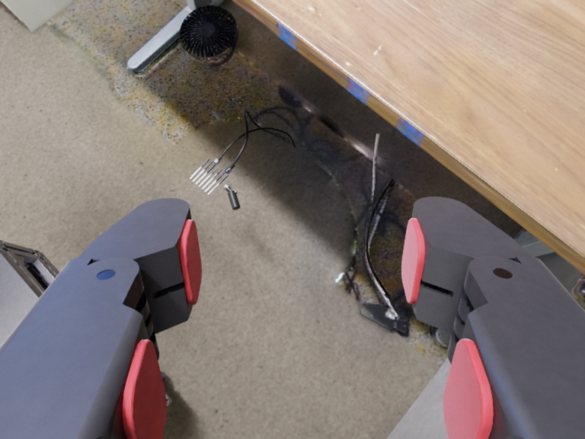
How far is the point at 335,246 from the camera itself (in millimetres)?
1232

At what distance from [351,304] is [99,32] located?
1.339 metres

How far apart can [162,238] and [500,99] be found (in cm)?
37.0

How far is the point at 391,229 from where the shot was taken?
1246mm

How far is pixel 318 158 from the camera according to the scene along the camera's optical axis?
1.309 metres

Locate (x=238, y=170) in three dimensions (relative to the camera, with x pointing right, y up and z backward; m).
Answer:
(-0.181, 0.165, -1.297)

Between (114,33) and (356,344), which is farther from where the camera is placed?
(114,33)

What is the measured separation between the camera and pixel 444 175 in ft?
4.241

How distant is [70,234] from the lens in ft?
4.073

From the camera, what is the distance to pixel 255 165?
1.301 meters

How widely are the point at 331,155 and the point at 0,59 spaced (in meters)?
1.256

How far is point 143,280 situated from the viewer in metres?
0.147

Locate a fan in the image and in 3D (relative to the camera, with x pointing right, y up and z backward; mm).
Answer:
[210, 42], at (-288, 624, -1357)

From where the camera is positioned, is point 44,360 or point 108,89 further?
point 108,89

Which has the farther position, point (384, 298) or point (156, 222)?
point (384, 298)

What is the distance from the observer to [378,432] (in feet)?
3.597

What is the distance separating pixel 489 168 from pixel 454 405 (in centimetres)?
30.7

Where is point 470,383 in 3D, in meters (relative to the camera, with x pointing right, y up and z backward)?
(0.047, -0.043, -0.101)
